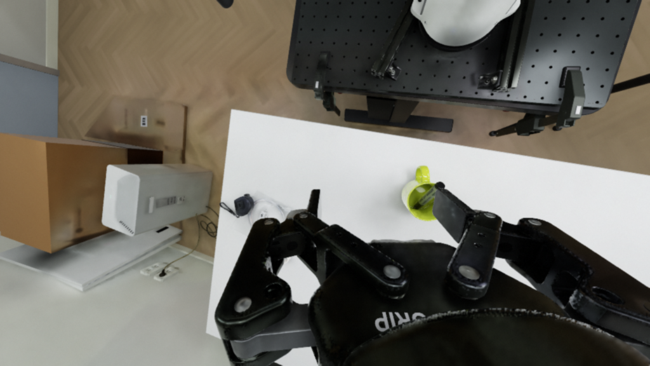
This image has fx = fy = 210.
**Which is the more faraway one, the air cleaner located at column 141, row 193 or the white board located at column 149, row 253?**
the white board

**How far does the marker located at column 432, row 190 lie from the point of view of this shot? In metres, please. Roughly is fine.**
approx. 0.43 metres

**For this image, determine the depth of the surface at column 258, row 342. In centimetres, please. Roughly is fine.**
approx. 7 centimetres

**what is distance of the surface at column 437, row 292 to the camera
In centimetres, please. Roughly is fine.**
approx. 7 centimetres

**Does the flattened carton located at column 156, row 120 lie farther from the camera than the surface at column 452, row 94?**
yes

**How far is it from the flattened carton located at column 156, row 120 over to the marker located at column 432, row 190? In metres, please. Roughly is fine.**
approx. 1.94 metres

